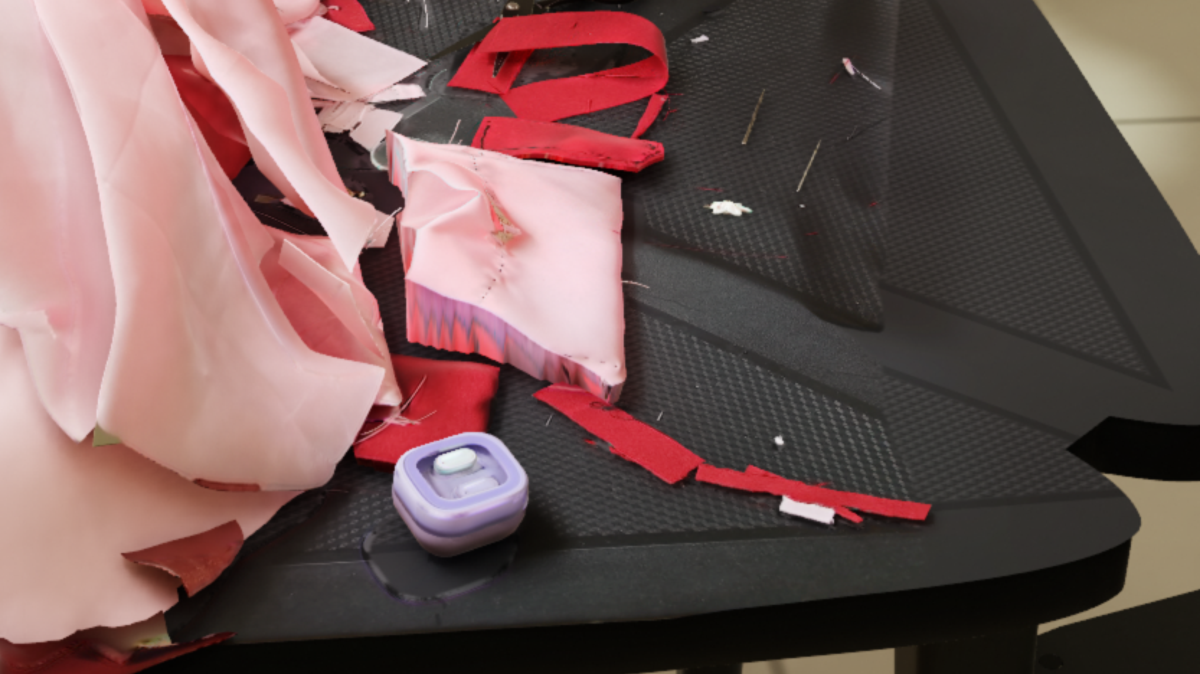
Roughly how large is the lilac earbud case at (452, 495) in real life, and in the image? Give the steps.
True size ≈ 5.6 cm
Endpoints: (399, 513), (525, 471)
Size in pixels = sqrt((525 - 399)^2 + (513 - 471)^2) = 133 px
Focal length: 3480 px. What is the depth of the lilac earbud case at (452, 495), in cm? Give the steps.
Distance = focal length * true size / size in pixels = 3480 * 5.6 / 133 = 146.5 cm
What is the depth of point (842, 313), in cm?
162.2
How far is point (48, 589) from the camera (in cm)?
139.1
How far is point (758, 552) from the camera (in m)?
1.461
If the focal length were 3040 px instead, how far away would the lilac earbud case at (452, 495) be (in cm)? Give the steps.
Distance = focal length * true size / size in pixels = 3040 * 5.6 / 133 = 128.0 cm
